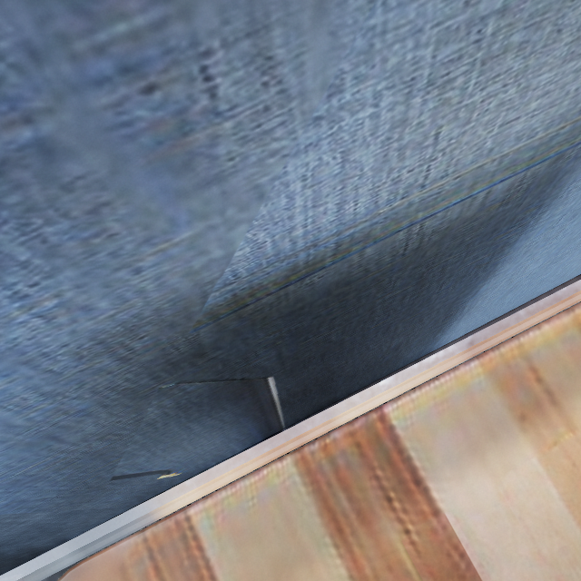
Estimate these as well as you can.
depth check: the point at (374, 122) beyond the point at (24, 144)?
A. No
B. Yes

B

farther from camera: the point at (198, 448) or the point at (246, 13)?
A. the point at (198, 448)
B. the point at (246, 13)

A

What's the range from the camera to the point at (415, 39)?
A. 5.4 inches
B. 9.6 inches

A

Need depth of the point at (450, 116) from the camera.
A. 7.1 inches
B. 3.5 inches

A

